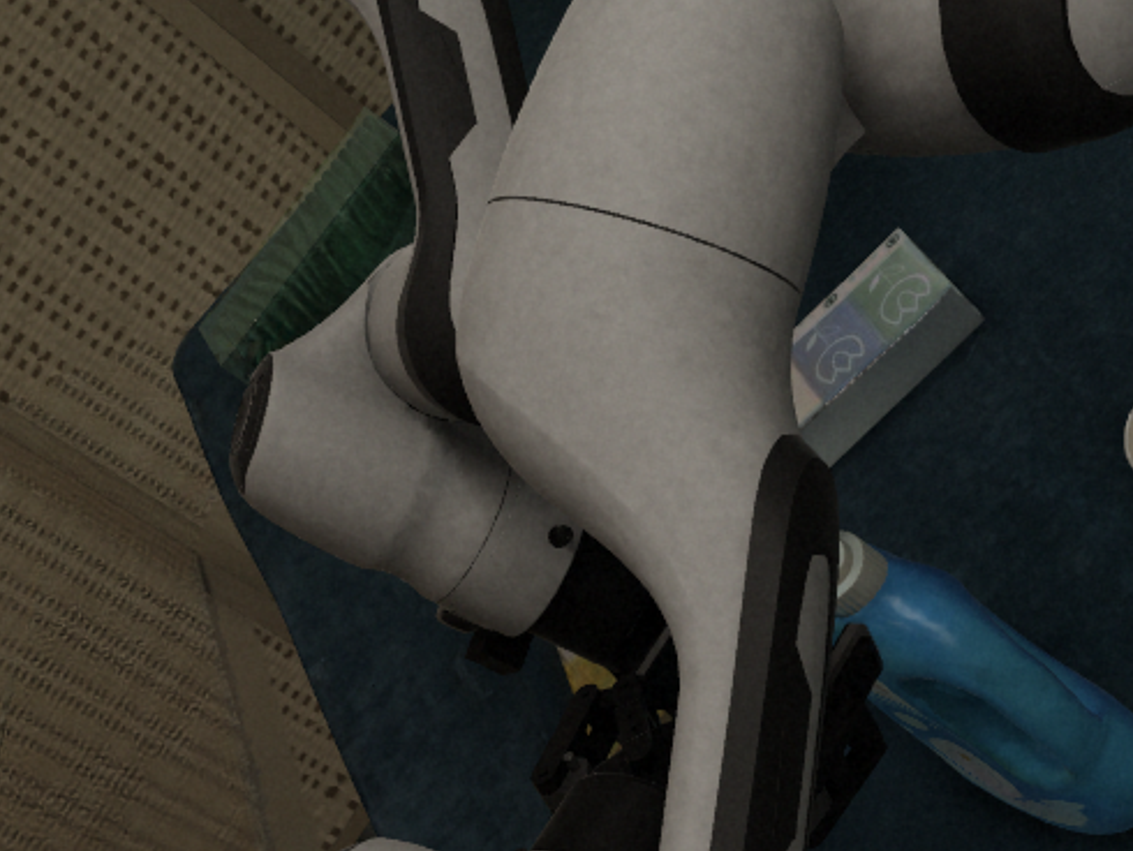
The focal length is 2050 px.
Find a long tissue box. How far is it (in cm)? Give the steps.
Position in the image: (882, 341)
Opposite edges: (821, 303), (907, 392)
Size in pixels = √((907 - 821)² + (392 - 303)²) = 124 px
Physical size ≈ 8.2 cm
Depth = focal length × physical size / size in pixels = 2050 × 8.2 / 124 = 135.6 cm
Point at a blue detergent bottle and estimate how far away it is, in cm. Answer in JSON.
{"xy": [956, 646], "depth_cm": 91.4}
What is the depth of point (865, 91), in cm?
70.9
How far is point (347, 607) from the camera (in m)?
1.585
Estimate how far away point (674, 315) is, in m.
0.635
